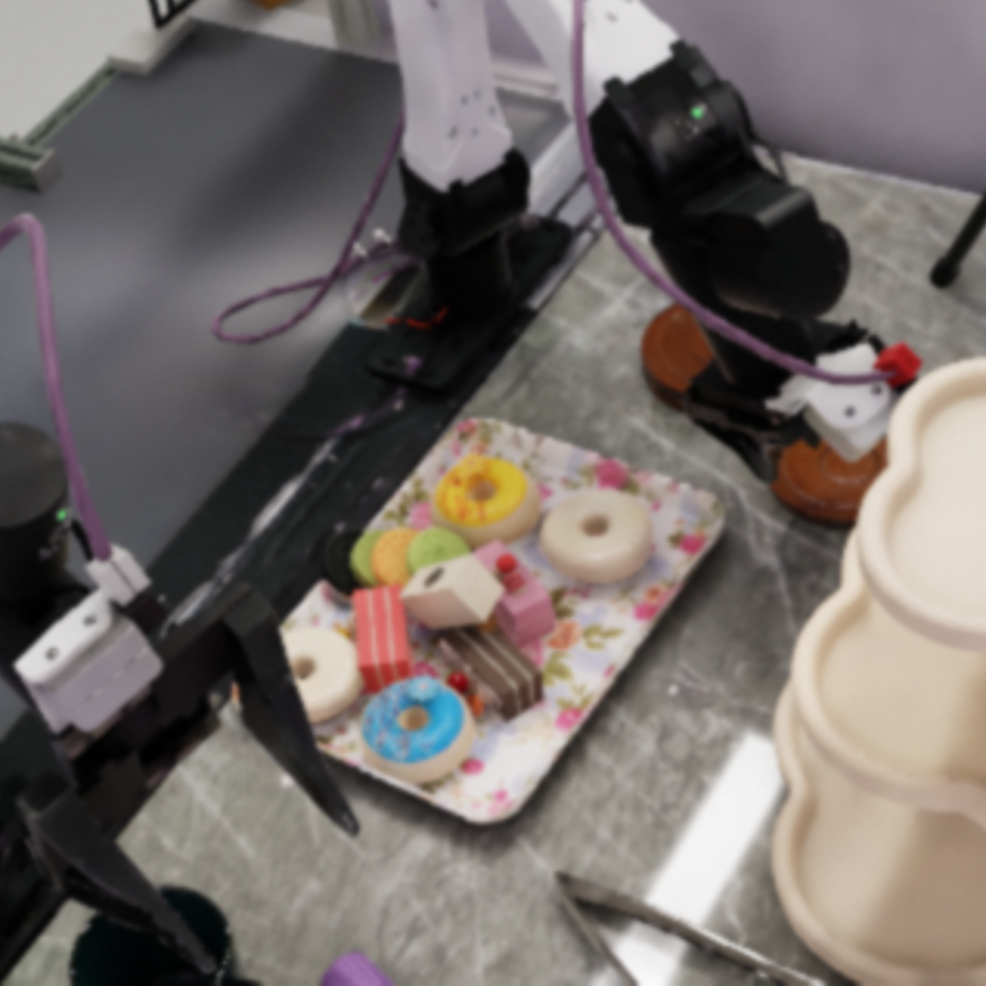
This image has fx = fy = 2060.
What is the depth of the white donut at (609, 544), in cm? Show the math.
Actual size ≈ 7.3 cm
Edges: (540, 536), (653, 536)
Size in the image = 653 - 540 = 113 px
Depth = focal length · actual size / size in the image = 2060 · 7.3 / 113 = 133.1 cm
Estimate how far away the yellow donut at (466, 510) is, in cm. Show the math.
Actual size ≈ 7.1 cm
Edges: (443, 475), (529, 529)
Size in the image = √((529 - 443)² + (529 - 475)²) = 102 px
Depth = focal length · actual size / size in the image = 2060 · 7.1 / 102 = 143.4 cm
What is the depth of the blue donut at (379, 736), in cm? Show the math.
Actual size ≈ 7.0 cm
Edges: (364, 756), (467, 704)
Size in the image = √((467 - 364)² + (756 - 704)²) = 115 px
Depth = focal length · actual size / size in the image = 2060 · 7.0 / 115 = 125.4 cm
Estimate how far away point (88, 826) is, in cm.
86.3
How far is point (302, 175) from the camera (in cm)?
174.0
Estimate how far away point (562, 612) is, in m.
1.331
